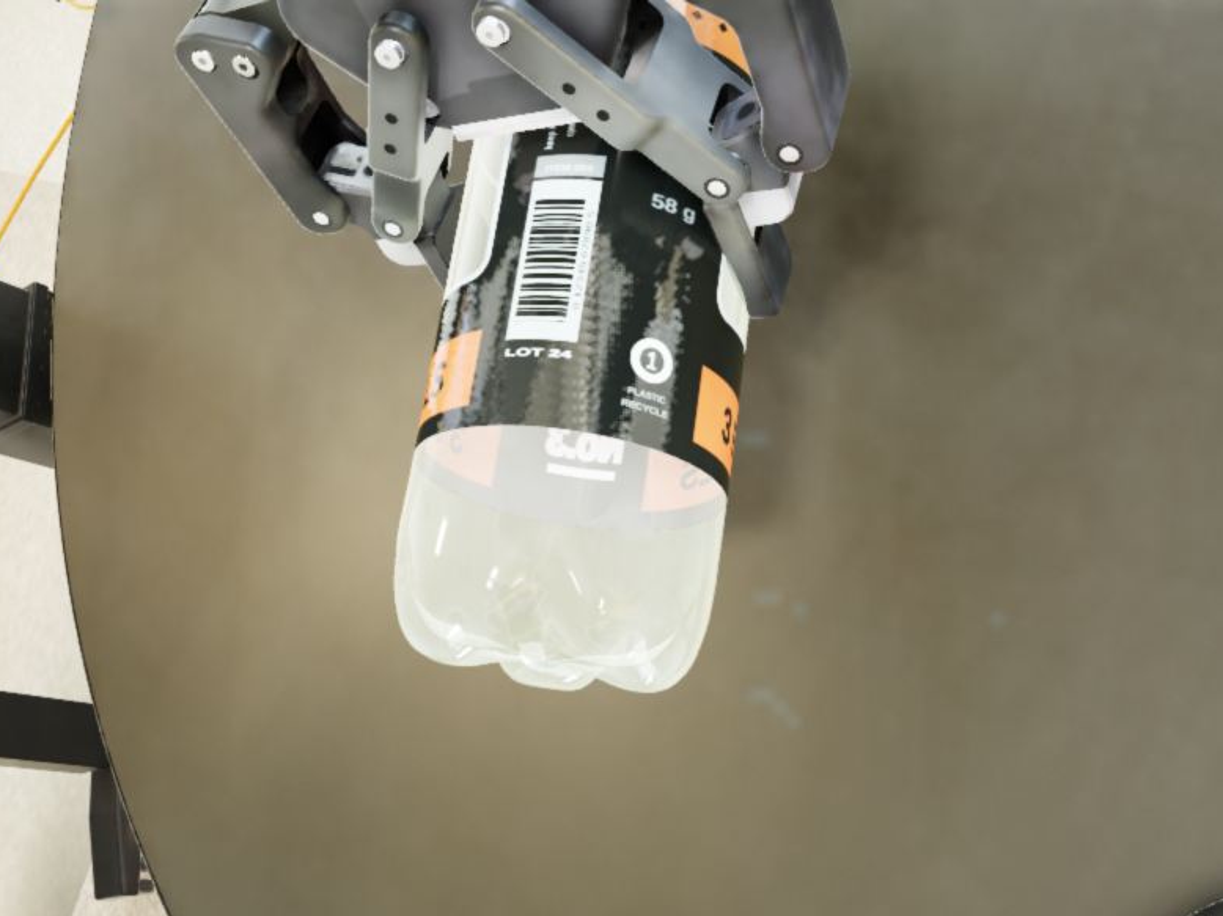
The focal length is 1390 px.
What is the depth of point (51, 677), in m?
2.023
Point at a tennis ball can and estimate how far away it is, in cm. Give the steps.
Pixel: (582, 563)
Opposite edges: (427, 379), (733, 438)
Apparent span = √((733 - 427)² + (438 - 379)²) = 312 px
Physical span ≈ 7.0 cm
Distance = focal length × physical span / apparent span = 1390 × 7.0 / 312 = 31.2 cm
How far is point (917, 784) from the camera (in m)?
0.342
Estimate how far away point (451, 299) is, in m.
0.321
